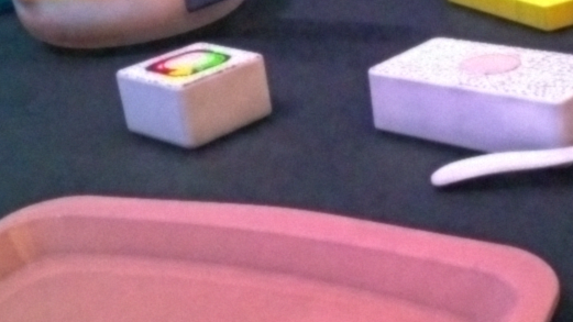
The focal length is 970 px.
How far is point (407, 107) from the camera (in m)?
0.299
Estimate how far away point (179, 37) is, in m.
0.455
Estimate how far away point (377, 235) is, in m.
0.223
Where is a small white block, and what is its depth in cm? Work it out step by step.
Position in the image: (195, 88)
Endpoints: (126, 120), (265, 71)
Apparent span = sqrt((265 - 126)^2 + (120 - 71)^2) = 147 px
Real span: about 5.1 cm
Distance = focal length * real span / apparent span = 970 * 5.1 / 147 = 33.7 cm
